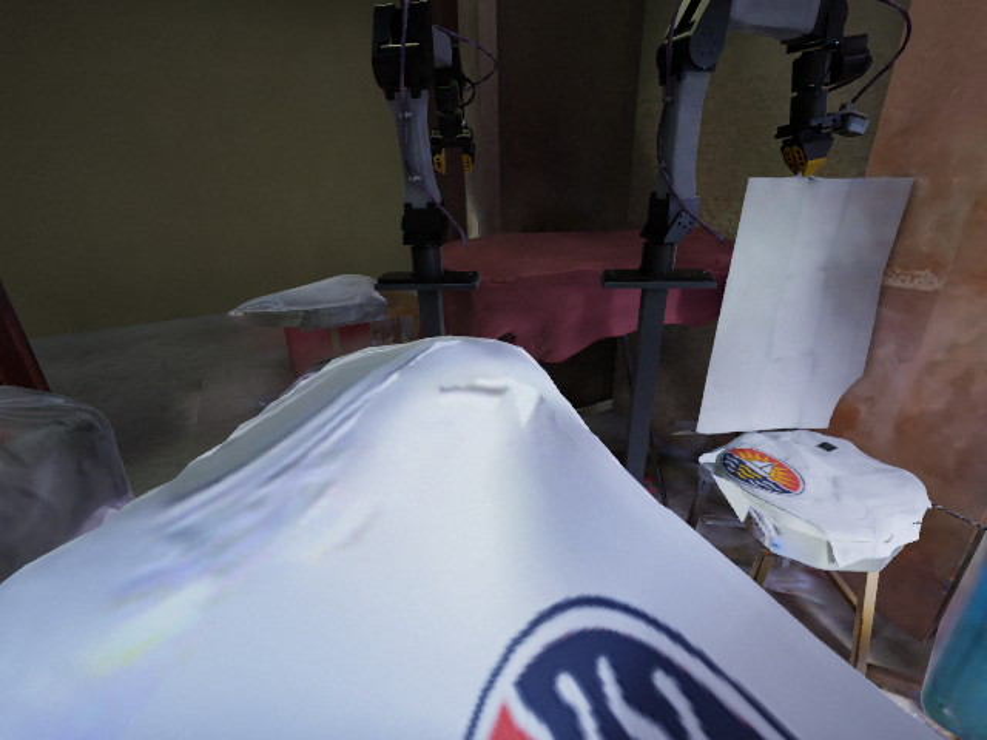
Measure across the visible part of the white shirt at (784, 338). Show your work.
Actual size ~ 55.5 cm
Edge pixels: (755, 430), (837, 179)
Apparent size = sqrt((837 - 755)**2 + (430 - 179)**2) = 264 px
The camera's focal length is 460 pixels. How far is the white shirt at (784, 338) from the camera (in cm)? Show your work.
Depth = focal length * actual size / apparent size = 460 * 55.5 / 264 = 96.7 cm
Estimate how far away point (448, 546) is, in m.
0.156
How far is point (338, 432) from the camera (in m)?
0.191
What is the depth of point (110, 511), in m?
1.000
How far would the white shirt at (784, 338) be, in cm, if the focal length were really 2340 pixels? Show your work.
Depth = focal length * actual size / apparent size = 2340 * 55.5 / 264 = 491.9 cm
